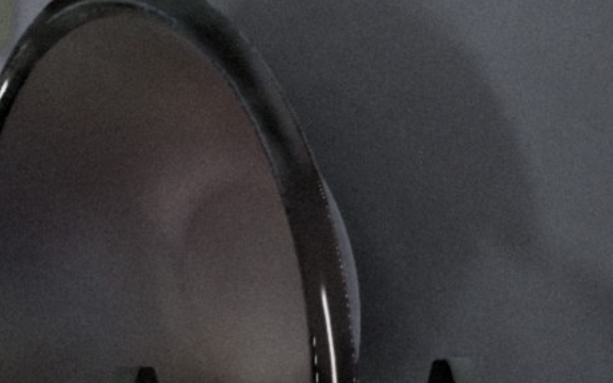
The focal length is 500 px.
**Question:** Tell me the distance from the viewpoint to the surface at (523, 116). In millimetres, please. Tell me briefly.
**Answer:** I'd estimate 137 millimetres.

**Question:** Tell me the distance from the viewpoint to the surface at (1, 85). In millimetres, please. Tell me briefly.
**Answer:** I'd estimate 179 millimetres.

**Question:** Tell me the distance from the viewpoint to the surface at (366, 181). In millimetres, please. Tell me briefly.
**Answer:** I'd estimate 168 millimetres.

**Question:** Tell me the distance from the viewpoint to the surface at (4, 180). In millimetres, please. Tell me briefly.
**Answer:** I'd estimate 201 millimetres.

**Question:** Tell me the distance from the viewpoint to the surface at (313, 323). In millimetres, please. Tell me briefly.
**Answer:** I'd estimate 89 millimetres.

